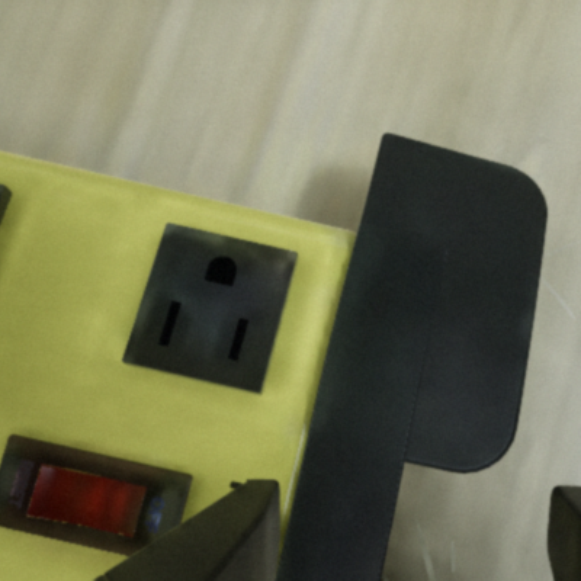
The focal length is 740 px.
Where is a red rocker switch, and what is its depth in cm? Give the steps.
Pixel: (77, 497)
Edge pixels: (33, 489), (140, 510)
Apparent size = sqrt((140 - 33)**2 + (510 - 489)**2) = 109 px
Physical size ~ 1.8 cm
Distance = focal length * physical size / apparent size = 740 * 1.8 / 109 = 12.2 cm
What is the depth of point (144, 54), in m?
0.19
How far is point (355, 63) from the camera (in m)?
0.19
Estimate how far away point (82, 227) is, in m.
0.14
